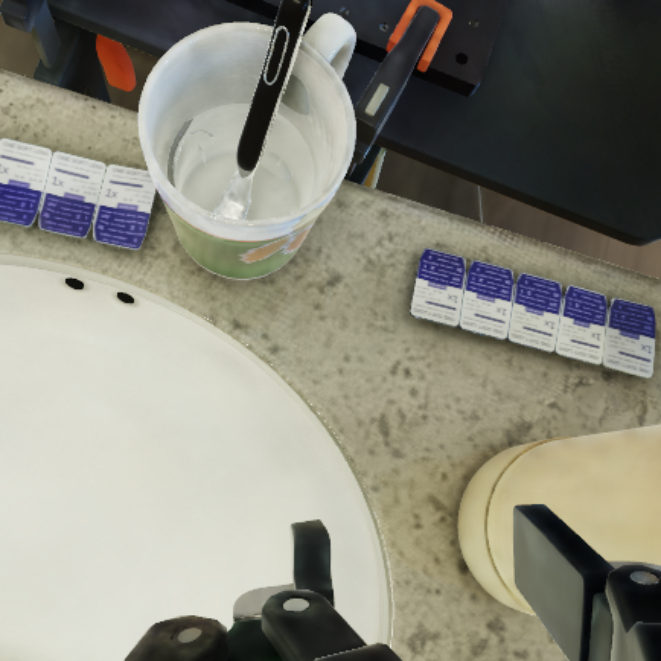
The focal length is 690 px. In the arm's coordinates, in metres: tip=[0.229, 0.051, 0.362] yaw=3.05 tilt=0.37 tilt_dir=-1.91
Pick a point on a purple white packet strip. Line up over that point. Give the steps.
Purple white packet strip: at (623, 331)
Going straight down, the gripper lands at: (284, 515)
Error right in the image ≈ 0.198 m
Error up in the image ≈ 0.097 m
Image right, in the arm's axes = (cos(yaw), sin(yaw)) = (cos(3.05), sin(3.05)) = (-0.996, 0.091)
Image up, in the arm's axes = (-sin(yaw), cos(yaw)) = (-0.091, -0.996)
Move = error right · image right + error up · image up = 0.198 · (-0.996, 0.091) + 0.097 · (-0.091, -0.996) = (-0.206, -0.079) m
New position = tip + move = (0.229, 0.051) + (-0.206, -0.079) = (0.023, -0.028) m
Distance to move = √((-0.206)² + (-0.079)²) = 0.221 m
Lined up already (within 0.02 m)? 0.221 ≥ 0.02, so no
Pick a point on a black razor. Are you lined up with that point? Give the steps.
Black razor: at (282, 35)
Going straight down, the gripper lands at: (284, 515)
Error right in the image ≈ -0.010 m
Error up in the image ≈ 0.203 m
Image right, in the arm's axes = (cos(yaw), sin(yaw)) = (cos(3.05), sin(3.05)) = (-0.996, 0.091)
Image up, in the arm's axes = (-sin(yaw), cos(yaw)) = (-0.091, -0.996)
Move = error right · image right + error up · image up = -0.010 · (-0.996, 0.091) + 0.203 · (-0.091, -0.996) = (-0.009, -0.203) m
New position = tip + move = (0.229, 0.051) + (-0.009, -0.203) = (0.220, -0.152) m
Distance to move = √((-0.009)² + (-0.203)²) = 0.203 m
Lined up (within 0.02 m)? 0.203 ≥ 0.02, so no
